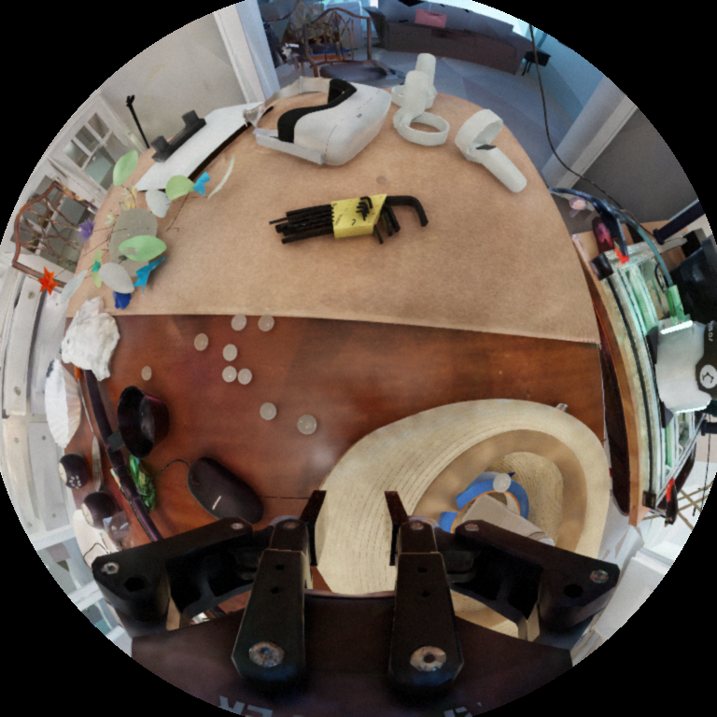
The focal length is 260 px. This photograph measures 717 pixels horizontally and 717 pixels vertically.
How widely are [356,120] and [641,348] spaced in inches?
21.37

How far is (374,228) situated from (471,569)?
32.4cm

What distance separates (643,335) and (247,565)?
551 millimetres

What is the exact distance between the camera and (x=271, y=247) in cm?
30.0

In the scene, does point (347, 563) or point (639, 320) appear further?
point (639, 320)

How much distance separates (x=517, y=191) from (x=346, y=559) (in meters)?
0.515

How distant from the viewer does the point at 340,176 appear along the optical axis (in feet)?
1.037

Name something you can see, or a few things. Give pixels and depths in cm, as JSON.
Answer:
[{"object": "flowered candle holder", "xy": [85, 464], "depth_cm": 25.3}, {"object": "chair", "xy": [358, 75], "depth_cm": 85.5}, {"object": "vr controller", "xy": [404, 115], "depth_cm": 28.9}, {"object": "small dark container", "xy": [152, 411], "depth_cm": 23.0}, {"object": "white fluted container", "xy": [68, 387], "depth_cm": 24.0}, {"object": "vr headset", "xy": [332, 125], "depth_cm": 23.3}]

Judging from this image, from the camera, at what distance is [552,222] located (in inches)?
11.86

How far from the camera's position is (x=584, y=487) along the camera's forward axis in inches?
5.99

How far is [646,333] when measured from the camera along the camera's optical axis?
0.236 meters

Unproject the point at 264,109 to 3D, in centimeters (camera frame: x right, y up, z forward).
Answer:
(-18.2, 48.2, 31.2)

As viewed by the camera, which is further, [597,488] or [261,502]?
[261,502]

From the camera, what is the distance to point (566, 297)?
282 millimetres

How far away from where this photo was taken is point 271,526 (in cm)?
8.1

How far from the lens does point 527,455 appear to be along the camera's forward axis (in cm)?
22.5

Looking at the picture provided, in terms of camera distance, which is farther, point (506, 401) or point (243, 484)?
point (243, 484)

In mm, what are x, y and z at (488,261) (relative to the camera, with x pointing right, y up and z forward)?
(169, 125, 291)
